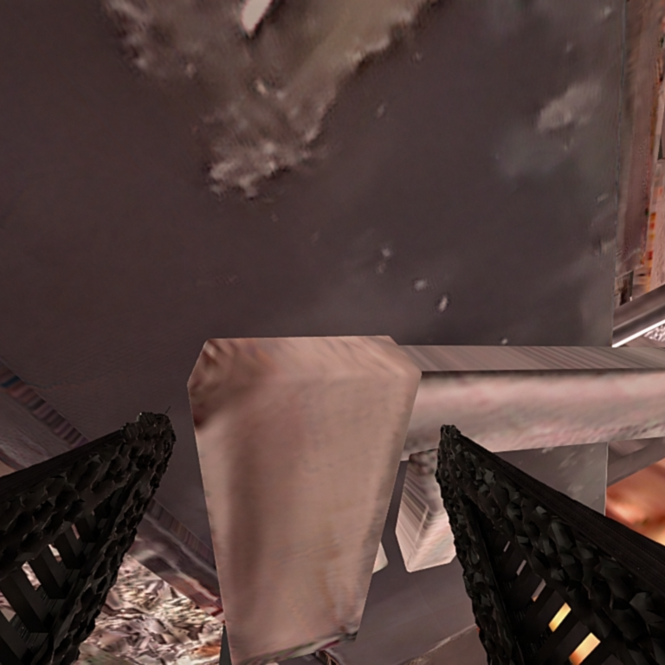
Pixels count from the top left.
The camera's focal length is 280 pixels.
**Question:** Give the straight-line distance between point (162, 493) and the tool tip. Measure in cm. Roughly is fine.
**Answer:** 11 cm.

**Question:** Estimate how far point (143, 67) sits to the left or right of the gripper tips. Measure in cm. Roughly is fine.
**Answer:** Left by 5 cm.

**Question:** Lateral shift needed to align the end effector with point (552, 169), in cm? Roughly is fine.
**Answer:** Right by 11 cm.

**Question:** Going 5.2 cm along the direction the fingers point: short of point (143, 67) still? Answer yes or no.
**Answer:** No.

**Question:** How far ahead along the tool axis is point (552, 169) from the TCP, in cm? Roughly is fine.
**Answer:** 7 cm.

